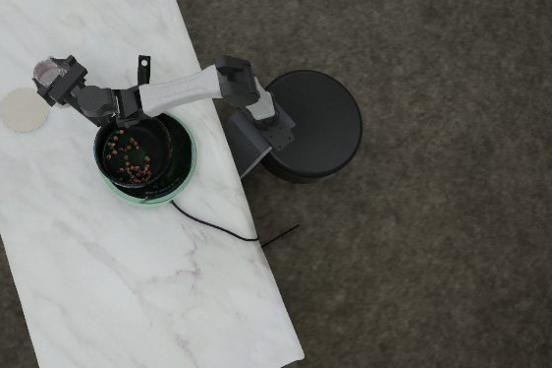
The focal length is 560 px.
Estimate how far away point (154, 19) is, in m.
1.657
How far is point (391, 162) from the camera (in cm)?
246.6
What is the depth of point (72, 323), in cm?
141.6
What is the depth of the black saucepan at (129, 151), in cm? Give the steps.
True size: about 19.5 cm
Edges: (93, 150), (171, 153)
Size in pixels = sqrt((171 - 93)^2 + (153 - 150)^2) = 78 px
Distance from the camera = focal length * true size / size in pixels = 560 * 19.5 / 78 = 140.0 cm
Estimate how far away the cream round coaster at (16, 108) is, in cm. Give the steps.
True size: about 12.6 cm
Edges: (8, 93), (38, 128)
Size in pixels = sqrt((38 - 8)^2 + (128 - 93)^2) = 46 px
Distance from the camera = focal length * true size / size in pixels = 560 * 12.6 / 46 = 153.4 cm
